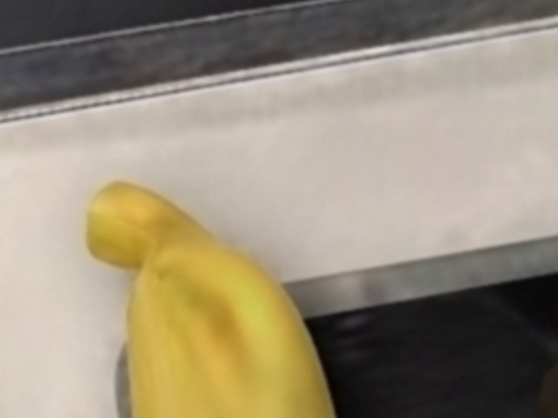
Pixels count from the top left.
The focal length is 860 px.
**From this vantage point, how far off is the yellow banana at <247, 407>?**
11 cm

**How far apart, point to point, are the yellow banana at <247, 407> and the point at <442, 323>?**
5 cm

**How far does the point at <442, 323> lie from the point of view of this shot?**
14 cm

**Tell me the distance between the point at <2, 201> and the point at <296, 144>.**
6 cm

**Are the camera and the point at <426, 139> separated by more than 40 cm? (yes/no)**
No

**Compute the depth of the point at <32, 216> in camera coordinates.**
16 cm

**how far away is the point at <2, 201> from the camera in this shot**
16 cm

